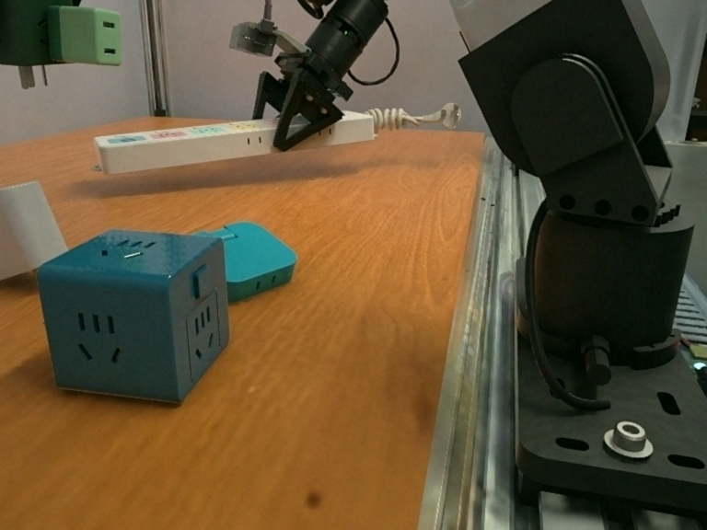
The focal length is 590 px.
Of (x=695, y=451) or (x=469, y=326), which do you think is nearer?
(x=695, y=451)

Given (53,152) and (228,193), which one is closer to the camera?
(228,193)

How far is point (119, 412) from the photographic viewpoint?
253mm

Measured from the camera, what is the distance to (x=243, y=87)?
1236 mm

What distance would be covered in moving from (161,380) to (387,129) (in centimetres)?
92.9

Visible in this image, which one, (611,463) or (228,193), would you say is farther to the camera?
(228,193)

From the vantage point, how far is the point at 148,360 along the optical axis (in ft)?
0.819

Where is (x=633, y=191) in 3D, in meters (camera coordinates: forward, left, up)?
(0.215, -0.101, 0.026)

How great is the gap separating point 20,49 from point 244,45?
0.252 metres

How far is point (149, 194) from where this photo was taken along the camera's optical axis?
611 mm

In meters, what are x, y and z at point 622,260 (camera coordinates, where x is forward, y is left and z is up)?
(0.235, -0.107, 0.002)

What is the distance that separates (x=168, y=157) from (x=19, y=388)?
1.217ft

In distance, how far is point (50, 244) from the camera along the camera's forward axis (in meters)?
0.366

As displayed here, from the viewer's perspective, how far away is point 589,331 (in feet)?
0.816

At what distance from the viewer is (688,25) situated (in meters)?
1.020

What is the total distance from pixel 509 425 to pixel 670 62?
40.51 inches

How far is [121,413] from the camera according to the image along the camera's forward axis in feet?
0.827
